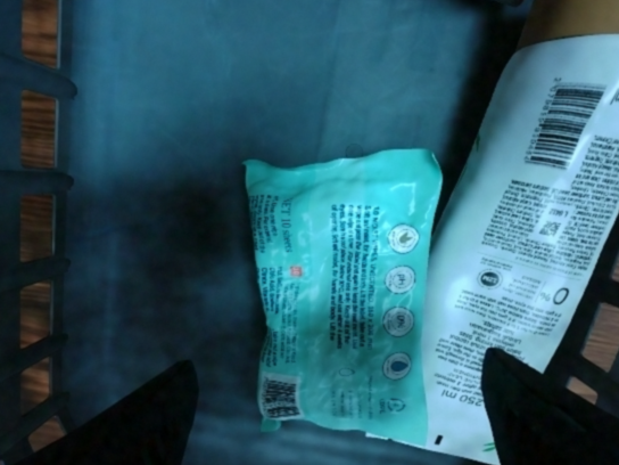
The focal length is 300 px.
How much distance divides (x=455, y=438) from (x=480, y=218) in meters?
0.116

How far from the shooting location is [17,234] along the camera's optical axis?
11.6 cm

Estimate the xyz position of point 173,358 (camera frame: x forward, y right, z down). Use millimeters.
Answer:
(159, -70, 65)

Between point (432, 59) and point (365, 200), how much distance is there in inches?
2.79

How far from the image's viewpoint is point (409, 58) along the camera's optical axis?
0.129m

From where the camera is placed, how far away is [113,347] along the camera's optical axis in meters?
0.160

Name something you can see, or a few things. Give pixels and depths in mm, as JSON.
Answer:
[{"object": "green wet wipes packet", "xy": [369, 269], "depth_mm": 118}]

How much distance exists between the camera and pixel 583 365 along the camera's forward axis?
12.4cm

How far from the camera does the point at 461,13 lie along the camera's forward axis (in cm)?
12.5

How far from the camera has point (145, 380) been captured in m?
0.162

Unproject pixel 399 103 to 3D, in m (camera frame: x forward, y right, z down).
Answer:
(0.132, 0.040, -0.057)

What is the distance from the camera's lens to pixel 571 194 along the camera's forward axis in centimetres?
9.4

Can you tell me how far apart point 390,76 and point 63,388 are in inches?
8.18

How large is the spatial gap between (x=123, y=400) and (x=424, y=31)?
0.163 meters

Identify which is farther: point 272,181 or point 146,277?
point 146,277

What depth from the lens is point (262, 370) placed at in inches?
5.09

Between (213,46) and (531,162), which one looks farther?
(213,46)
